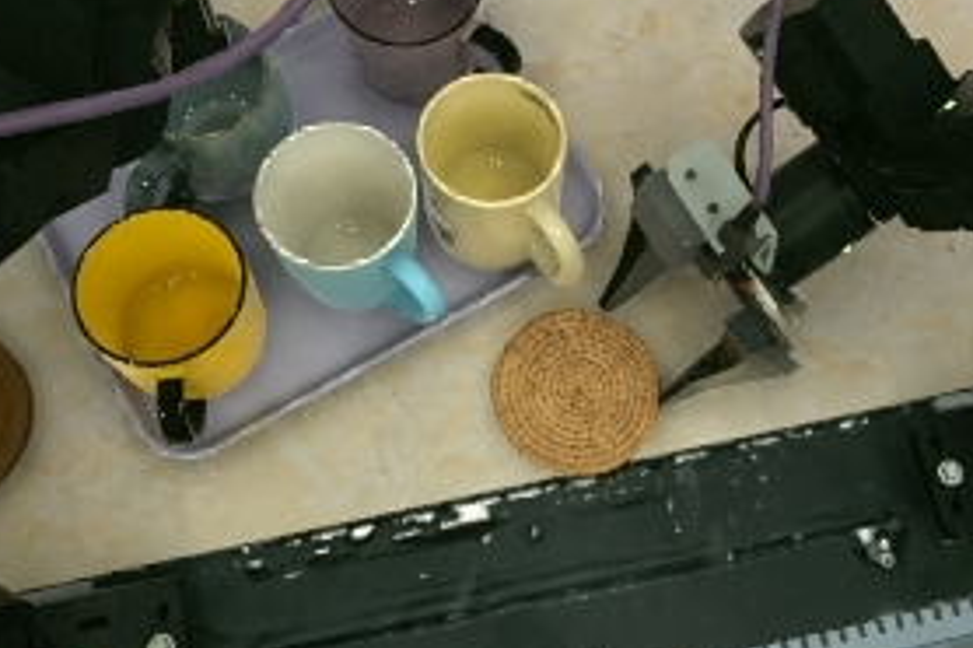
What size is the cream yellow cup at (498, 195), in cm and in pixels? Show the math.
True size ≈ 11.3 cm
Opposite edges: (482, 73), (508, 265)
Apparent size = √((508 − 482)² + (265 − 73)²) = 194 px
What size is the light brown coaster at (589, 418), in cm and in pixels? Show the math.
True size ≈ 9.7 cm
Opposite edges: (500, 355), (650, 430)
Apparent size = √((650 − 500)² + (430 − 355)²) = 168 px
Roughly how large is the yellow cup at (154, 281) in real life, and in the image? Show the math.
True size ≈ 11.1 cm
Opposite edges: (109, 224), (235, 384)
Apparent size = √((235 − 109)² + (384 − 224)²) = 204 px
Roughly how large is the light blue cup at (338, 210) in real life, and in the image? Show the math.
True size ≈ 10.4 cm
Opposite edges: (318, 123), (361, 308)
Apparent size = √((361 − 318)² + (308 − 123)²) = 190 px
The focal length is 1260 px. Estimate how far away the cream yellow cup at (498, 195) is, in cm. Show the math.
Depth = focal length × true size ÷ apparent size = 1260 × 11.3 ÷ 194 = 73.4 cm
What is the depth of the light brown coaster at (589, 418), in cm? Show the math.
Depth = focal length × true size ÷ apparent size = 1260 × 9.7 ÷ 168 = 72.8 cm
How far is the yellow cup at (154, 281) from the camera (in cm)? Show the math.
Depth = focal length × true size ÷ apparent size = 1260 × 11.1 ÷ 204 = 68.6 cm
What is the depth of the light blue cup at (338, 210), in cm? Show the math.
Depth = focal length × true size ÷ apparent size = 1260 × 10.4 ÷ 190 = 69.0 cm
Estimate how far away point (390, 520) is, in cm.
70.1
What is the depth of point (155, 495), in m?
0.699
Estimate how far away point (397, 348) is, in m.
0.718
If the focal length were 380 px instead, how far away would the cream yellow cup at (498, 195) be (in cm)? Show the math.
Depth = focal length × true size ÷ apparent size = 380 × 11.3 ÷ 194 = 22.1 cm
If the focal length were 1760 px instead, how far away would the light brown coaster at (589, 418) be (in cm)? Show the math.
Depth = focal length × true size ÷ apparent size = 1760 × 9.7 ÷ 168 = 101.6 cm
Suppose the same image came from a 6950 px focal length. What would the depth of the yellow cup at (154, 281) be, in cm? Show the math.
Depth = focal length × true size ÷ apparent size = 6950 × 11.1 ÷ 204 = 378.2 cm
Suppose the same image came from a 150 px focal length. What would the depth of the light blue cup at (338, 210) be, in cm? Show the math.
Depth = focal length × true size ÷ apparent size = 150 × 10.4 ÷ 190 = 8.2 cm
